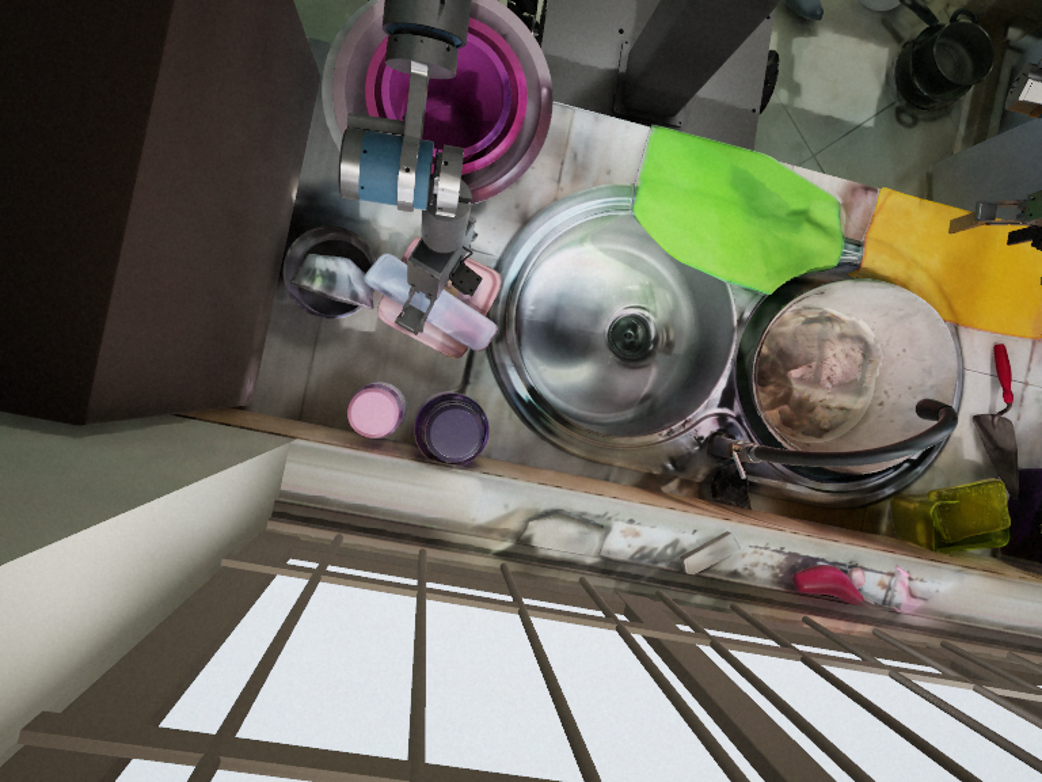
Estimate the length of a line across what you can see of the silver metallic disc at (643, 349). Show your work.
Actual span ≈ 38.8 cm
Opposite edges: (530, 265), (710, 399)
Span in the image = sqrt((710 - 530)^2 + (399 - 265)^2) = 224 px
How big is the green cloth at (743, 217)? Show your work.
Actual span ≈ 36.9 cm
Opposite edges: (633, 186), (843, 246)
Span in the image = sqrt((843 - 633)^2 + (246 - 186)^2) = 218 px
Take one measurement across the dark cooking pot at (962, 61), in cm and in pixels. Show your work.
Actual span ≈ 18.3 cm
Opposite edges: (932, 35), (978, 82)
Span in the image = sqrt((978 - 932)^2 + (82 - 35)^2) = 66 px
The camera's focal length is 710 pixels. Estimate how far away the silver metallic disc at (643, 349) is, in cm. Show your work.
Distance from the camera = focal length * actual span / span in the image = 710 * 38.8 / 224 = 123.0 cm
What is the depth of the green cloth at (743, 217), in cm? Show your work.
Distance from the camera = focal length * actual span / span in the image = 710 * 36.9 / 218 = 120.2 cm
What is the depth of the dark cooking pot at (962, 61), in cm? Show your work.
Distance from the camera = focal length * actual span / span in the image = 710 * 18.3 / 66 = 196.9 cm
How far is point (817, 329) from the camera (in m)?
1.271
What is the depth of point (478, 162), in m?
0.941
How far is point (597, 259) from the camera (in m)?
1.281
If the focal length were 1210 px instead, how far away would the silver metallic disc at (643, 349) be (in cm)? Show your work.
Distance from the camera = focal length * actual span / span in the image = 1210 * 38.8 / 224 = 209.6 cm
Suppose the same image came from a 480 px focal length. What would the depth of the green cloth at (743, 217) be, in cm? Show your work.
Distance from the camera = focal length * actual span / span in the image = 480 * 36.9 / 218 = 81.2 cm
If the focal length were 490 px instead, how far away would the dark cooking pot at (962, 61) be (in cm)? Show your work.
Distance from the camera = focal length * actual span / span in the image = 490 * 18.3 / 66 = 135.9 cm
